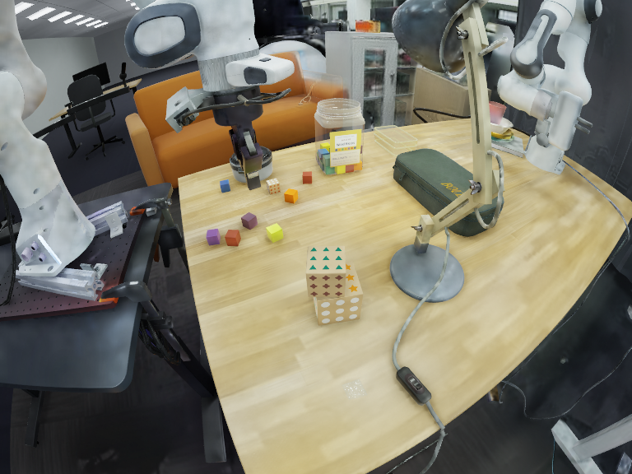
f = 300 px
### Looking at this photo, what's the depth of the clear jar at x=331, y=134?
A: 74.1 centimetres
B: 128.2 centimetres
A

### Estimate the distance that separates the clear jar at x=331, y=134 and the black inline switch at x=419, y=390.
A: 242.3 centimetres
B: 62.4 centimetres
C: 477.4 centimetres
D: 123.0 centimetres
B

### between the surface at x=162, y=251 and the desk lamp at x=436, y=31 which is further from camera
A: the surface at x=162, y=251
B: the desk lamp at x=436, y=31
A

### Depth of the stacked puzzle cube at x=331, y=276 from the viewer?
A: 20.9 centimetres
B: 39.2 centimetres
B

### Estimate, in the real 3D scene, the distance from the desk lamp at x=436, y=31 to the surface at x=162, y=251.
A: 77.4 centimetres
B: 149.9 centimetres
A

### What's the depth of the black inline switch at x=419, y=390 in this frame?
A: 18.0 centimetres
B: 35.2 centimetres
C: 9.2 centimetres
B

